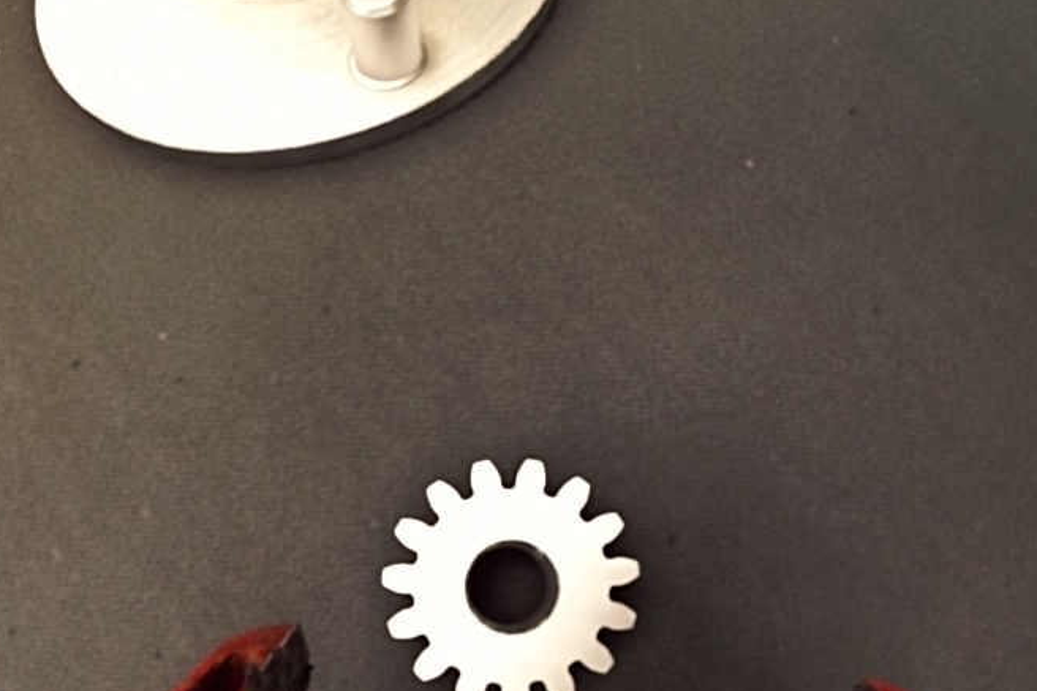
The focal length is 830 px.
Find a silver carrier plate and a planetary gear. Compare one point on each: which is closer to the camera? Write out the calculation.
Silver carrier plate: pixel (272, 81), depth ≈ 16.5 cm
Planetary gear: pixel (451, 544), depth ≈ 13.4 cm
Depths: 13.4 < 16.5
Answer: planetary gear
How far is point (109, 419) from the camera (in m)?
0.160
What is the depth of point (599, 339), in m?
0.166
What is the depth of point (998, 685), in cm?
15.8
